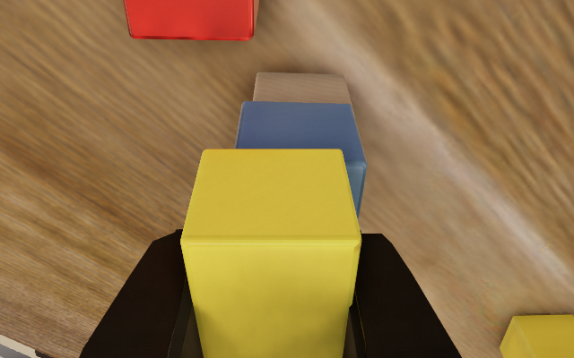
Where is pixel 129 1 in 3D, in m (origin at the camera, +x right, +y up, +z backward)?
(-0.037, 0.041, -0.103)

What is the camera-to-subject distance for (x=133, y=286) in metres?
0.084

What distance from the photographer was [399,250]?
0.196 m

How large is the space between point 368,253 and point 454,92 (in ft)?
0.280

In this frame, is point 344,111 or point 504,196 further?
point 504,196

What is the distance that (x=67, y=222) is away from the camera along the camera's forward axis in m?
0.185

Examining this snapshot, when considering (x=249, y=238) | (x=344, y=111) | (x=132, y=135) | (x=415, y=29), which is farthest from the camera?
(x=132, y=135)

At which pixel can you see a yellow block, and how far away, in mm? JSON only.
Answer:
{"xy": [271, 223], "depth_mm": 74}

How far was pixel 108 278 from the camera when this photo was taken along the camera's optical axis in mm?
205

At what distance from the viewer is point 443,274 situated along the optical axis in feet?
0.674

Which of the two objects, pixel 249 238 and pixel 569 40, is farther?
pixel 569 40

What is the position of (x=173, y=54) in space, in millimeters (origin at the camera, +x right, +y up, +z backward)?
(-37, 40, -143)

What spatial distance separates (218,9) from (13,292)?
0.182 metres

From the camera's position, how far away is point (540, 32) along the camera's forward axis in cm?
14.0

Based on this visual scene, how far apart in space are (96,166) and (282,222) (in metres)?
0.119

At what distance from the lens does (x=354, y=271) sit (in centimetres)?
7.5

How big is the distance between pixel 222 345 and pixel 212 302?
0.53 inches

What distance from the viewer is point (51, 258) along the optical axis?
0.197 metres
